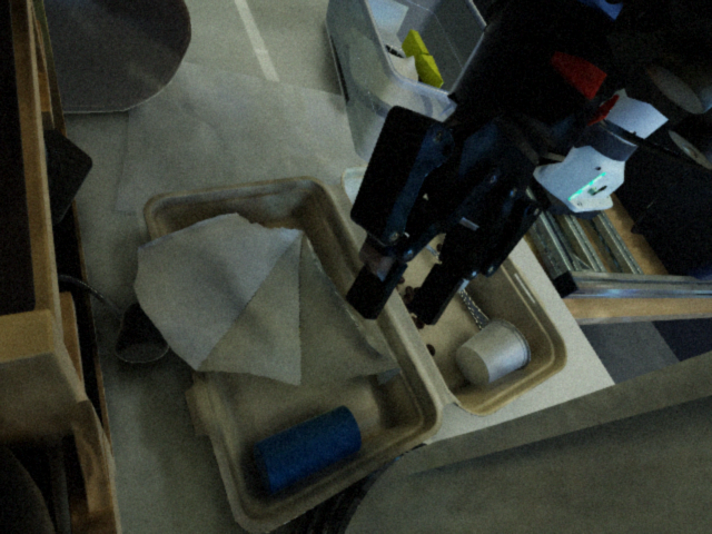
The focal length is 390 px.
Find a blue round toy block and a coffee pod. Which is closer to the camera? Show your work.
Blue round toy block: pixel (285, 468), depth ≈ 22.1 cm
Coffee pod: pixel (477, 353), depth ≈ 32.1 cm
Depths: 22.1 < 32.1
Answer: blue round toy block
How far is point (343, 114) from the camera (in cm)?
47.5
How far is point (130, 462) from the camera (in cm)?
21.9
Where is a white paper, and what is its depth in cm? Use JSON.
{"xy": [174, 273], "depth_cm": 24.7}
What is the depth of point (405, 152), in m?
0.168
